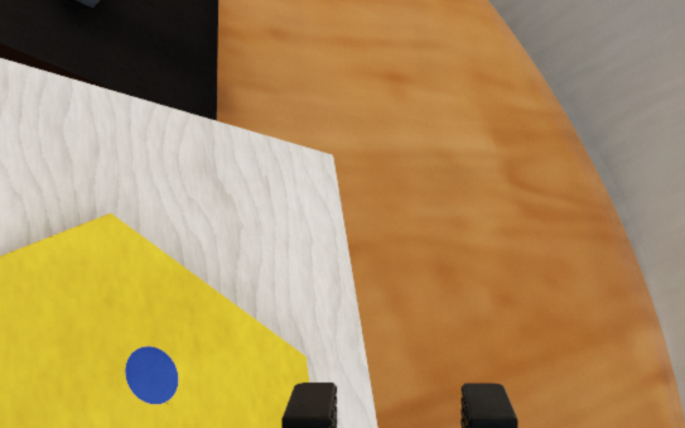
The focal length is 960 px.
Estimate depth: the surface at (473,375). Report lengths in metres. 0.448 meters
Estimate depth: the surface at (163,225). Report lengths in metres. 0.254 meters
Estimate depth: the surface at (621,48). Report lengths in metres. 0.668 meters
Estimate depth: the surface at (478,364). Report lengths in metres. 0.454 meters
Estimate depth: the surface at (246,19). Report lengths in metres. 0.446 meters
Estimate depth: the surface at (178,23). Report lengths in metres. 0.396 meters
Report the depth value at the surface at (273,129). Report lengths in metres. 0.426 meters
